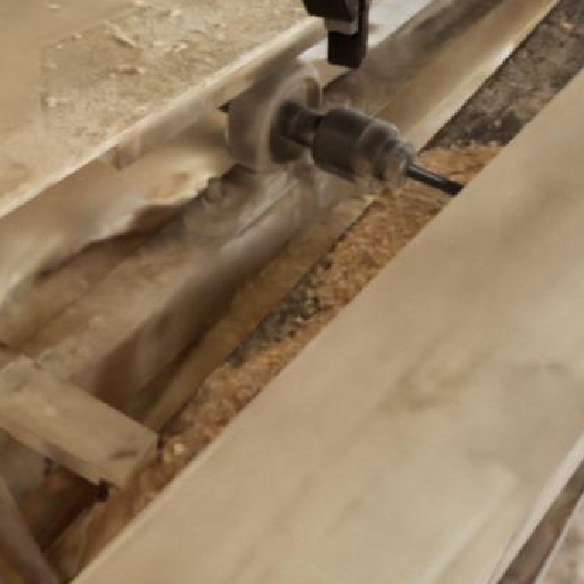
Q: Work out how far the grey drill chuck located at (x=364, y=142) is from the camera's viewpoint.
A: 65.8 cm, roughly.
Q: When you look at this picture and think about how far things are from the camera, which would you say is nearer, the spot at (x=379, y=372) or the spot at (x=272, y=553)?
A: The spot at (x=272, y=553) sits closer.
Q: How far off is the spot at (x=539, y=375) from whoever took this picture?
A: Roughly 49.6 cm.
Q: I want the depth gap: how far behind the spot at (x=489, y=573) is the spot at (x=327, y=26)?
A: Around 7.5 cm, I think.
